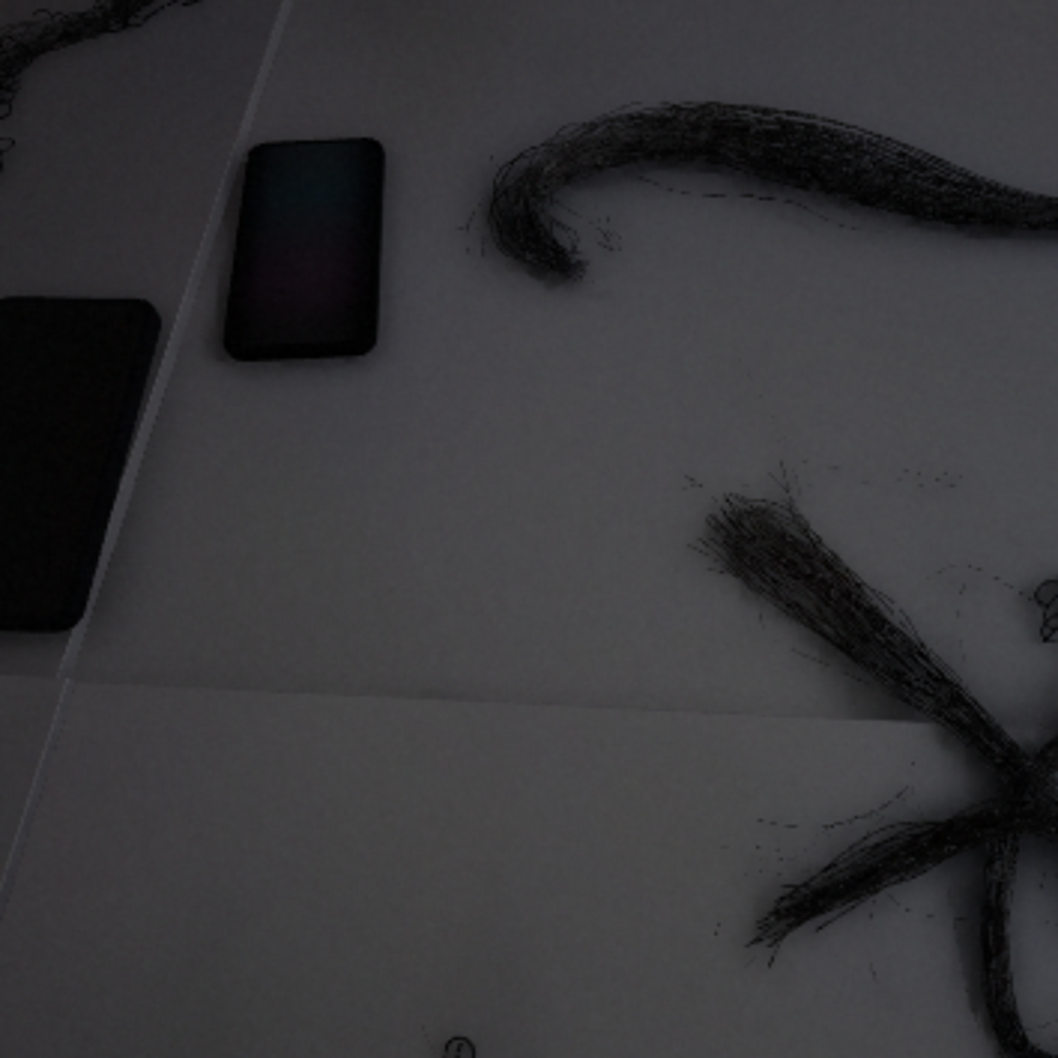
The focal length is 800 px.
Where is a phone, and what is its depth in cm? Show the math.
Pixel: (339, 189)
Edge pixels: (236, 246), (382, 252)
Apparent size = sqrt((382 - 236)^2 + (252 - 246)^2) = 146 px
Actual size ≈ 7.2 cm
Depth = focal length * actual size / apparent size = 800 * 7.2 / 146 = 39.5 cm
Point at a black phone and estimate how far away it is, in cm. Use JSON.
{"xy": [25, 482], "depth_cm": 33.3}
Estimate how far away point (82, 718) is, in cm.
30.0
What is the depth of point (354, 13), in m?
0.470
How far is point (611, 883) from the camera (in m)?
0.275
